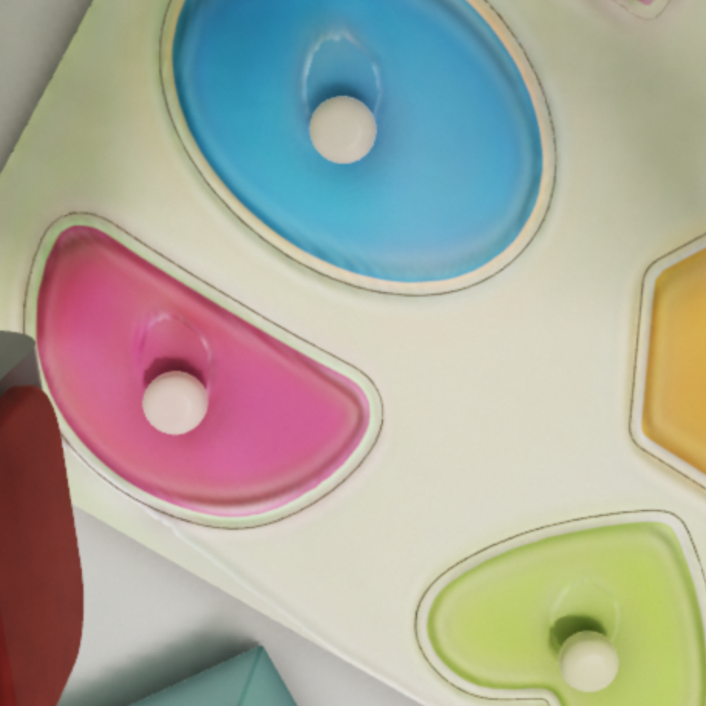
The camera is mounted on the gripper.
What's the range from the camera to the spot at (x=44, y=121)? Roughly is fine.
That's 0.23m.
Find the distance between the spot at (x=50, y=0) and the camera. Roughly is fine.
I'd estimate 0.24m.
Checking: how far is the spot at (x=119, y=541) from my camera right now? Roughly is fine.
Depth: 0.27m.
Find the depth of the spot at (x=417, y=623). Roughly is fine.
Roughly 0.25m from the viewpoint.
